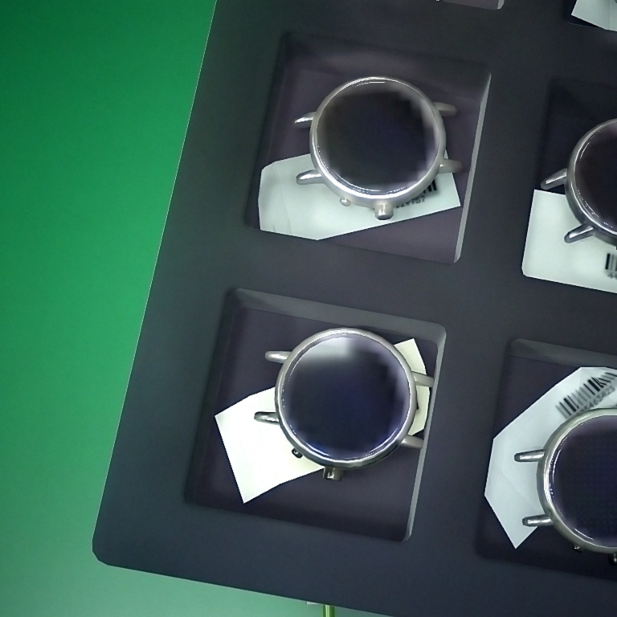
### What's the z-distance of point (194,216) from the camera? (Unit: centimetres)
roughly 35.0 cm

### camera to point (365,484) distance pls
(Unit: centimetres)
roughly 36.1 cm

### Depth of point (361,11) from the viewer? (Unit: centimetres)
roughly 36.2 cm

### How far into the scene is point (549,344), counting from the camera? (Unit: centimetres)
roughly 34.3 cm

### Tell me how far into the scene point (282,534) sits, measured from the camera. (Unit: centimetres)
roughly 33.2 cm

